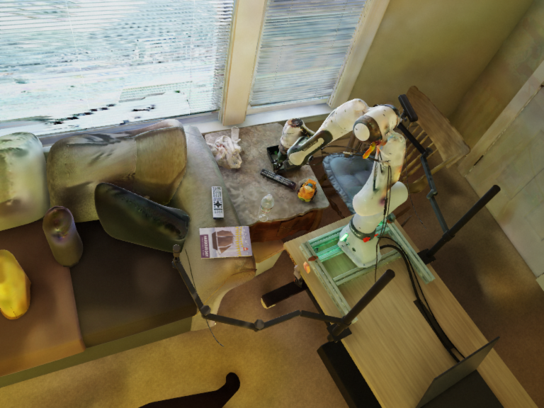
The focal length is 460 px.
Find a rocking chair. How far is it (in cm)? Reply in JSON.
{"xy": [452, 154], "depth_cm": 256.1}
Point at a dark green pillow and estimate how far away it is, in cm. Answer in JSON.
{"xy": [110, 207], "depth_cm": 206.3}
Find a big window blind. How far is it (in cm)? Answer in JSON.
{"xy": [90, 109], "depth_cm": 237.0}
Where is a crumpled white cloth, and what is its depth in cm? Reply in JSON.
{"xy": [228, 154], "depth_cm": 250.4}
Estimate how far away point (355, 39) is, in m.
2.587
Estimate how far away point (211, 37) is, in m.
2.247
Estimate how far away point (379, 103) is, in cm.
319.1
